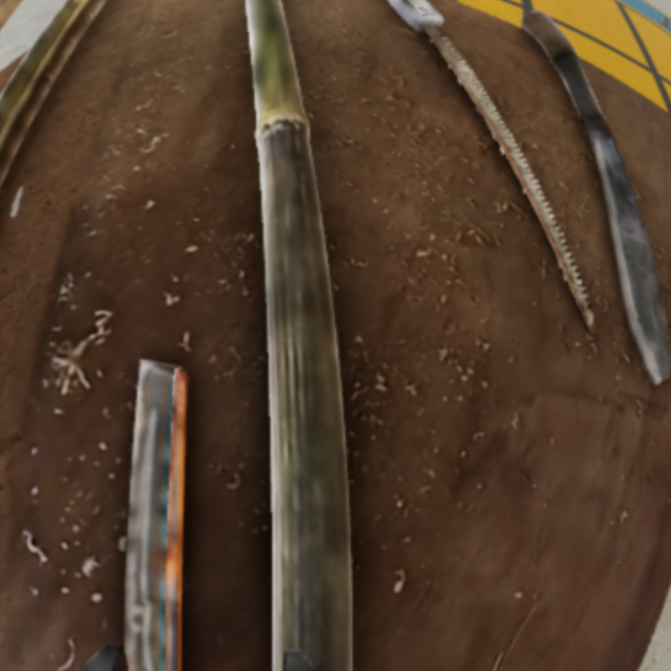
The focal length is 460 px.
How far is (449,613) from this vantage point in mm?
154

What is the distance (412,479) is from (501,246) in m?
0.129

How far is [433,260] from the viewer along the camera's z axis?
0.219 meters

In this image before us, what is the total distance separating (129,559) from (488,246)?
0.713ft

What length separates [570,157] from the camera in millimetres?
275

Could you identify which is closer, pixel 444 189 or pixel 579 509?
pixel 579 509

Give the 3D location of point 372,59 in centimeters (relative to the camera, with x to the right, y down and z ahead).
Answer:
(3.5, -19.7, 29.1)

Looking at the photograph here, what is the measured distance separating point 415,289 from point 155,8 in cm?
33.5

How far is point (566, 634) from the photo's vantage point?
154mm

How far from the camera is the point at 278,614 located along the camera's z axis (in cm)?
13.1

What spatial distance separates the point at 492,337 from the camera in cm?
20.6

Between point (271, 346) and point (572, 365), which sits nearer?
point (271, 346)

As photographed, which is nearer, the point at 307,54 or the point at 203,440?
the point at 203,440

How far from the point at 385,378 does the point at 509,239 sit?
11.0 centimetres

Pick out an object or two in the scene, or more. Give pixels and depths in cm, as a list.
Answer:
- green bamboo pole [315, 547]: 13.4 cm
- machete [565, 57]: 31.1 cm

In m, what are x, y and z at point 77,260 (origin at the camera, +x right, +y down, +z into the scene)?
(-0.123, -0.037, 0.194)

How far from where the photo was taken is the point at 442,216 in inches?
9.14

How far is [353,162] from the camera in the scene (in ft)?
0.788
